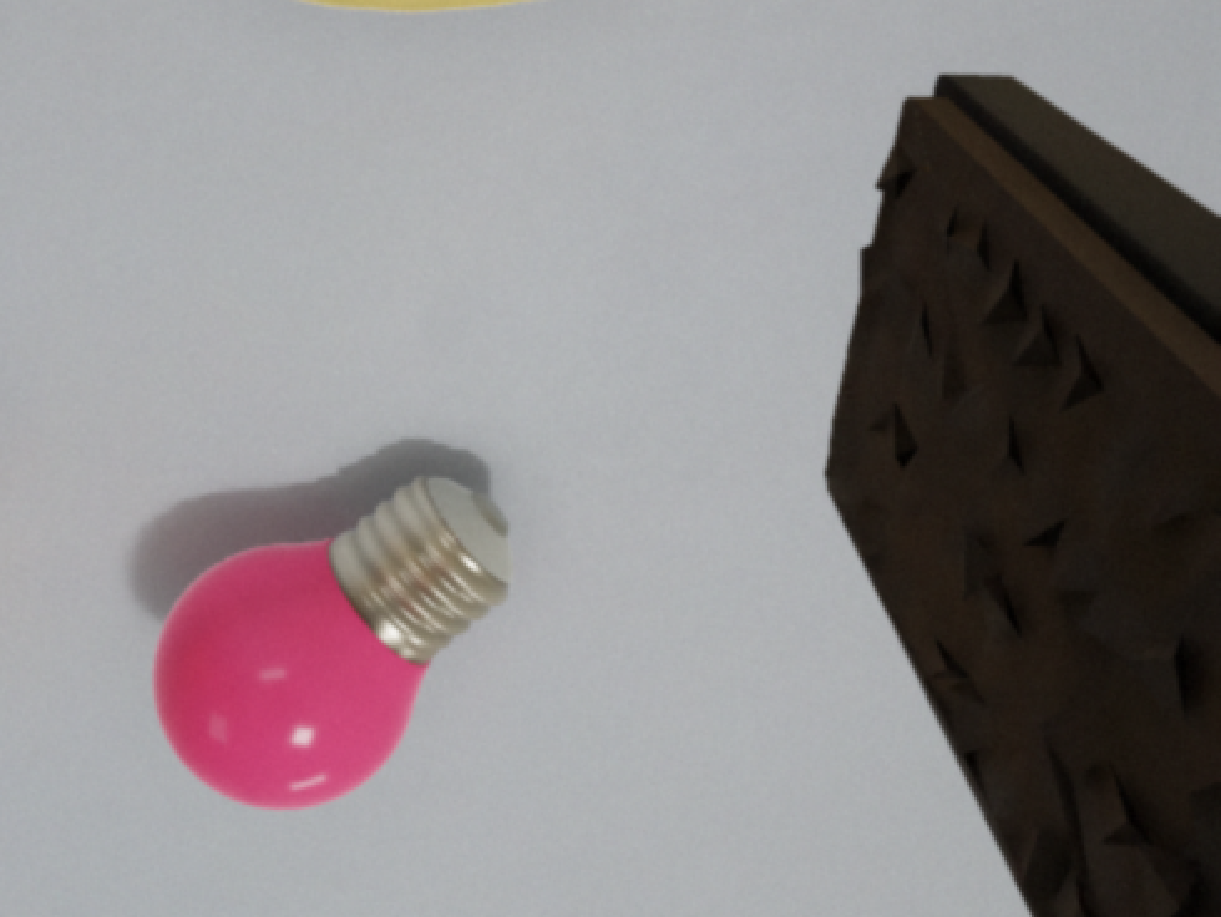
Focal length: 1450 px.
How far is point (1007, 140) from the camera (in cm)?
6.9
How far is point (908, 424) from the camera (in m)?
0.076
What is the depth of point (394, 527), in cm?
22.3
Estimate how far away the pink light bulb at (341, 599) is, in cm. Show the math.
True size ≈ 6.0 cm
Endpoints: (205, 784), (432, 478)
Size in the image = √((432 − 205)² + (784 − 478)²) = 381 px
Distance from the camera = focal length × true size ÷ size in the image = 1450 × 6.0 ÷ 381 = 22.8 cm
